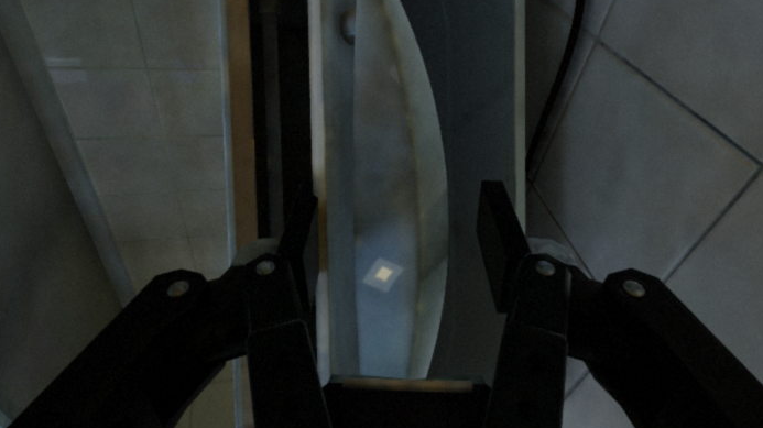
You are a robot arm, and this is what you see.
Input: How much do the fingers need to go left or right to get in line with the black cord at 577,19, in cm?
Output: 10.1 centimeters right.
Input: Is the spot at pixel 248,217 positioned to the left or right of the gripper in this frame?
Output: Left.
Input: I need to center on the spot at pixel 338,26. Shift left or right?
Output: Left.
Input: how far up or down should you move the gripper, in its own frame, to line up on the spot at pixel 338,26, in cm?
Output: 5.5 centimeters up.
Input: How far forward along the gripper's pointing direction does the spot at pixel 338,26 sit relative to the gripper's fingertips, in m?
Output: 0.013 meters.
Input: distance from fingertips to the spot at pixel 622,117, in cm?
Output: 14.3 centimeters.
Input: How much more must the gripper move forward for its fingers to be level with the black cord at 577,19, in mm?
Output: 135 millimeters.
